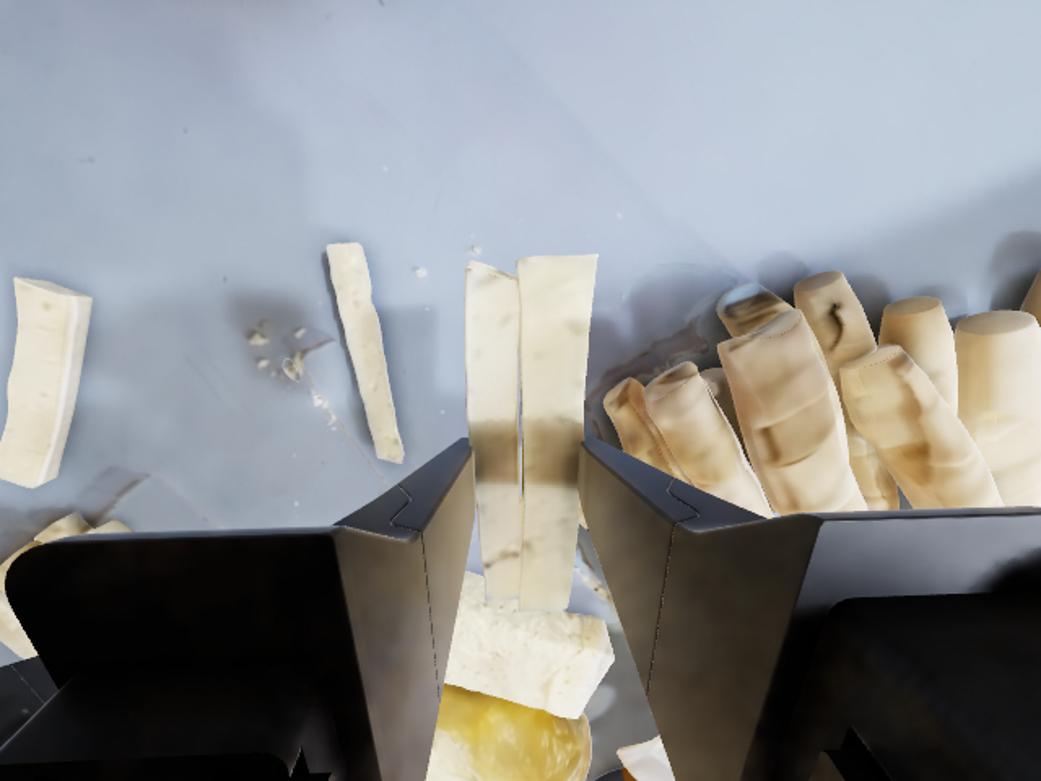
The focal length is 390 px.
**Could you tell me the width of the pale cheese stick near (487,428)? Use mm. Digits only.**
12

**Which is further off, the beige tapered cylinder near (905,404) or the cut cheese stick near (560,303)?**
beige tapered cylinder

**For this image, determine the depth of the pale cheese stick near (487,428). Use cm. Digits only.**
9.5

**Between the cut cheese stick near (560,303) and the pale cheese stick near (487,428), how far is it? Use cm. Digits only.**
3.5

